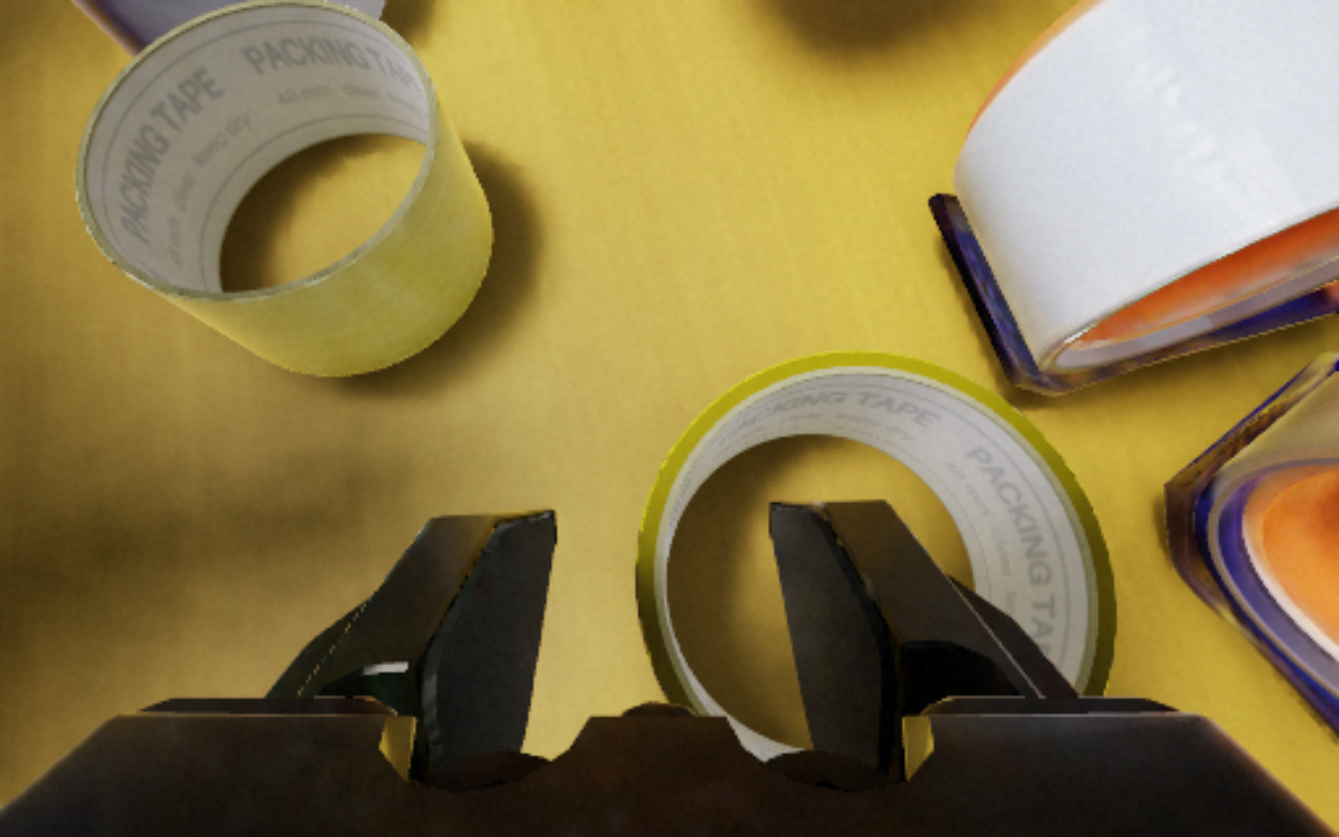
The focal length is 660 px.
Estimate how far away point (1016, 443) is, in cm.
12.5
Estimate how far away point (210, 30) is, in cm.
15.8
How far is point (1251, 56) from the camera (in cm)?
10.5
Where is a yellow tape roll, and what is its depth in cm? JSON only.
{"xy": [989, 485], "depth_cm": 14.3}
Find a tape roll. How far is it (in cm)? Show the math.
Position in the image: (422, 273)
Edges: (209, 324), (389, 28)
Size in the image = sqrt((389 - 209)^2 + (324 - 28)^2) = 346 px
Physical size: about 8.1 cm
Depth = focal length * physical size / size in the image = 660 * 8.1 / 346 = 15.5 cm
